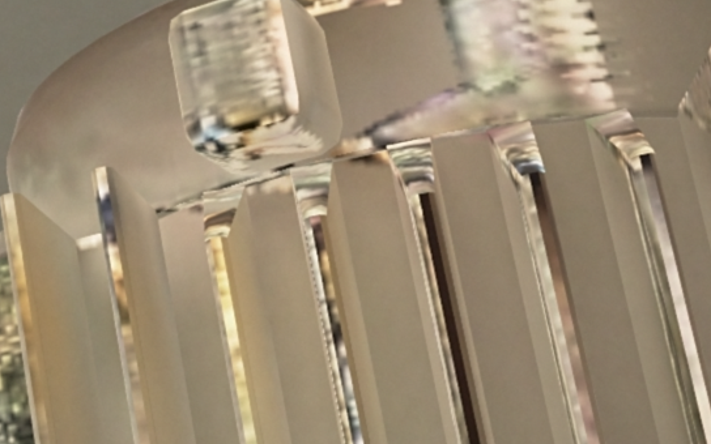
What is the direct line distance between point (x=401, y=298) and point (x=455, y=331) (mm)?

28

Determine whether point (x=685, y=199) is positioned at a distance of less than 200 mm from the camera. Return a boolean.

False

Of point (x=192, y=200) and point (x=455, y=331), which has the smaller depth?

point (x=455, y=331)

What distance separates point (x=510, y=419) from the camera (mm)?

271

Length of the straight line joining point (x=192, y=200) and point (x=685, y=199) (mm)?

75

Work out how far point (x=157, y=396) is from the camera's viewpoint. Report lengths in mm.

262

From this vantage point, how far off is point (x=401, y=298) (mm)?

276

